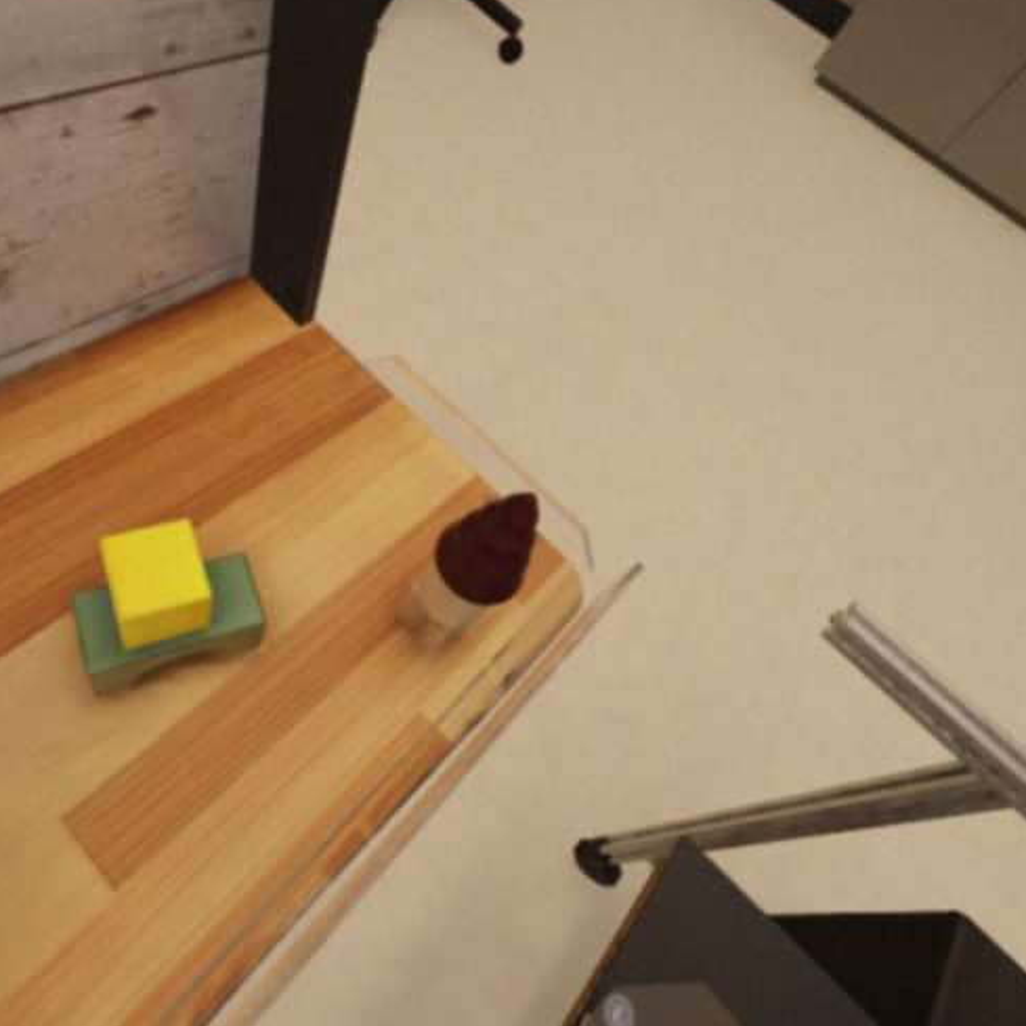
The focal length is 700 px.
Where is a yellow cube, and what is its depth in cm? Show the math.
Pixel: (164, 569)
Endpoints: (145, 526), (171, 637)
Apparent span = sqrt((171 - 145)^2 + (637 - 526)^2) = 114 px
Real span: about 3.9 cm
Depth = focal length * real span / apparent span = 700 * 3.9 / 114 = 23.9 cm
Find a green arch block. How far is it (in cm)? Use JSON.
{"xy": [93, 624], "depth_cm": 23.9}
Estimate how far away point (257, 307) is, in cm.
37.3
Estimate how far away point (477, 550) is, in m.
0.234
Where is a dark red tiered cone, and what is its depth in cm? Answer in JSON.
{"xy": [466, 557], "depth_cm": 23.6}
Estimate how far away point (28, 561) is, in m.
0.274
